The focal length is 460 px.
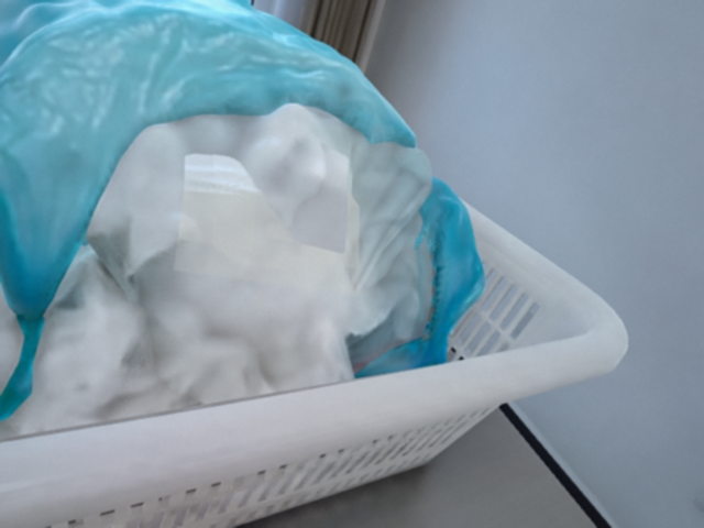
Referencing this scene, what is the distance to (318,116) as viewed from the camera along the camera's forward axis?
21.8 cm

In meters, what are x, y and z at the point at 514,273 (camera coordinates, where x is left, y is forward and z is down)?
(-0.101, 0.286, 0.006)

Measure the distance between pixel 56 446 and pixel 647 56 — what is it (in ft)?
4.470

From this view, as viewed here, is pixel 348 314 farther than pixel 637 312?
No

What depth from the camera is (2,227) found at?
153 millimetres

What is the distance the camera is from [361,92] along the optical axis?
0.222 m

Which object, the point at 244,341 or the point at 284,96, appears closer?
the point at 284,96

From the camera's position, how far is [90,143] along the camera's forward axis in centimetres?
16.8

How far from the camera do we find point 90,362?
0.580 feet

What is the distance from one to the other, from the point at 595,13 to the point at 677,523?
4.102ft

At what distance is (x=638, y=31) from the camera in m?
1.112

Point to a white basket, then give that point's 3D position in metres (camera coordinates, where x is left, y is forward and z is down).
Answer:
(228, 449), at (0.031, 0.116, 0.047)

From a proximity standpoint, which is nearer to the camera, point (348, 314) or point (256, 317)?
point (256, 317)

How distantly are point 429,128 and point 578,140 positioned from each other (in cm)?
64.6

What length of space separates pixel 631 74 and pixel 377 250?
3.830 ft

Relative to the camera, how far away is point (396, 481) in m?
0.281

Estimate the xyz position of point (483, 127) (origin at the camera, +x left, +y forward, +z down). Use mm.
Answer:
(-439, 1540, -458)

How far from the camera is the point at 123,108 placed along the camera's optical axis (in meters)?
0.178

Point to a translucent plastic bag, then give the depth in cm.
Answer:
[240,240], 17.8 cm
